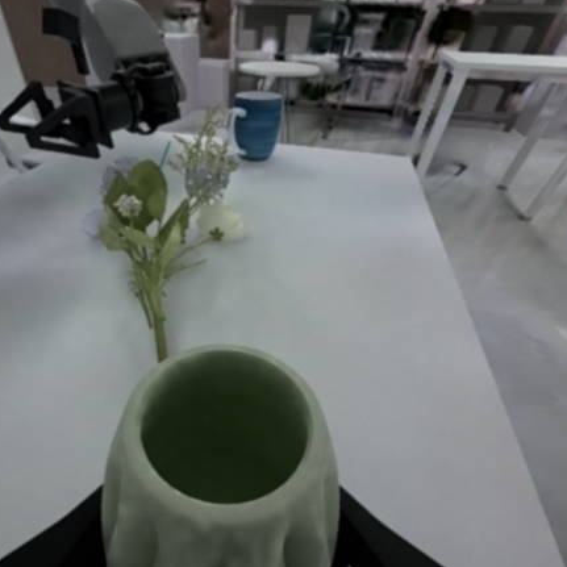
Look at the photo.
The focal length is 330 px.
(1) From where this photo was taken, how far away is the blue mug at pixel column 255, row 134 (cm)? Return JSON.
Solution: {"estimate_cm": 56.1}
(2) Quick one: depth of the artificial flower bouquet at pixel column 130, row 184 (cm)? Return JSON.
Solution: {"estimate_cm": 28.2}
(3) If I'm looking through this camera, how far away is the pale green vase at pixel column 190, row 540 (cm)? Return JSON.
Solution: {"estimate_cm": 3.6}
